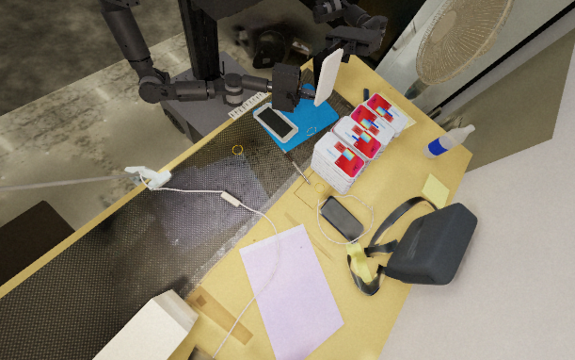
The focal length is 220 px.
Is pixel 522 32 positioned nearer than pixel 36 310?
No

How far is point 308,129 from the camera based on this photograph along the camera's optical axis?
0.87 metres

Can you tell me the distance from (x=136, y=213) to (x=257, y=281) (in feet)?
1.30

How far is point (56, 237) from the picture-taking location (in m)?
0.86

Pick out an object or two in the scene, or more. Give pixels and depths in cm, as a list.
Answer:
- white carton [128,345]: 41.0 cm
- pale lavender paper sheet [287,302]: 64.5 cm
- blue work mat [307,112]: 90.0 cm
- black bag [438,243]: 61.6 cm

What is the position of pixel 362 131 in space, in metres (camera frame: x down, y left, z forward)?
(-0.168, -0.262, 0.765)

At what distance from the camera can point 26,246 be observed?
82.9 centimetres

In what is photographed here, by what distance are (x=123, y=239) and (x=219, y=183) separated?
295 millimetres

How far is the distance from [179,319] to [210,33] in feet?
4.05

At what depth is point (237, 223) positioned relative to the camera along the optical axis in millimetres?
692

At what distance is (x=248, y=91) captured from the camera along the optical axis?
1.44 metres

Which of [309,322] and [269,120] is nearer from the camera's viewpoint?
[309,322]

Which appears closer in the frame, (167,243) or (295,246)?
(167,243)

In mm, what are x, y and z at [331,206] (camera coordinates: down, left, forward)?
(92, -155, 771)

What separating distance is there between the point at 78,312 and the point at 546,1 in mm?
2104

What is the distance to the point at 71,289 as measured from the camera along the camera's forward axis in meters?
0.55

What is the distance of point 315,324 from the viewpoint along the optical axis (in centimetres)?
64.2

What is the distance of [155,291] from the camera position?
0.59 m
